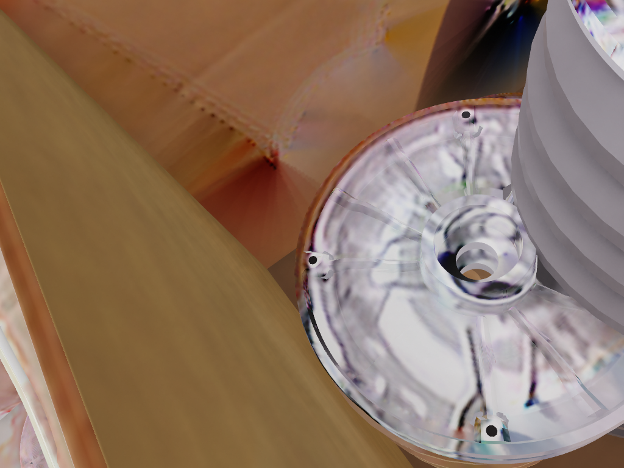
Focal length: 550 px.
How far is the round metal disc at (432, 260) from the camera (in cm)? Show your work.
Real span ≈ 13.7 cm
Edge pixels: (376, 131), (518, 458)
Apparent span = sqrt((518 - 376)^2 + (458 - 131)^2) = 357 px
Distance = focal length * real span / apparent span = 550 * 13.7 / 357 = 21.1 cm
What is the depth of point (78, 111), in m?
0.20
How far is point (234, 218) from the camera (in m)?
0.37
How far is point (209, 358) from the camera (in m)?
0.13
